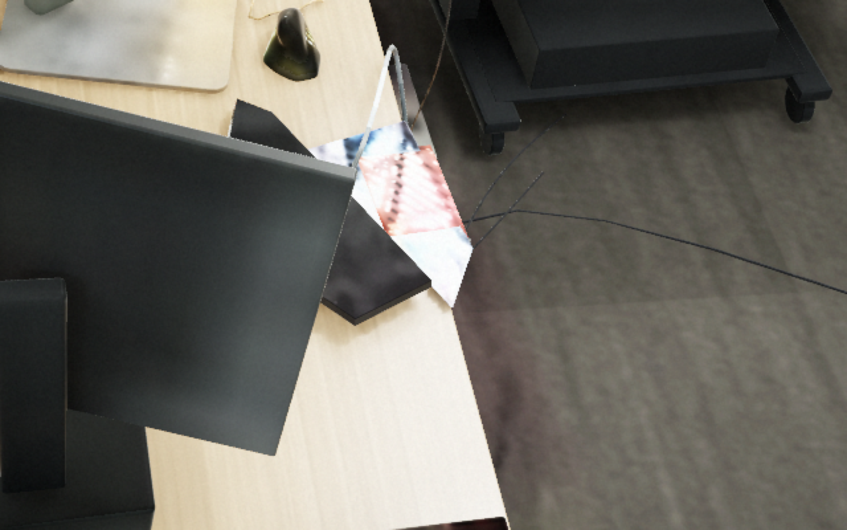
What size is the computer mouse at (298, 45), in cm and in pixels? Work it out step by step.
Physical span ≈ 6.5 cm
Edges: (271, 36), (320, 54)
Span in the image = √((320 − 271)² + (54 − 36)²) = 52 px
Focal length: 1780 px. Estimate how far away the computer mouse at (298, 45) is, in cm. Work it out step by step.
Distance from the camera = focal length × physical span ÷ span in the image = 1780 × 6.5 ÷ 52 = 222.5 cm
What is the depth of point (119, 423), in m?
1.756
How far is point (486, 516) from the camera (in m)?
1.843
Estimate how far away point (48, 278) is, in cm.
149.8
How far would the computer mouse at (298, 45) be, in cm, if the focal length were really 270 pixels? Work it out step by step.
Distance from the camera = focal length × physical span ÷ span in the image = 270 × 6.5 ÷ 52 = 33.8 cm
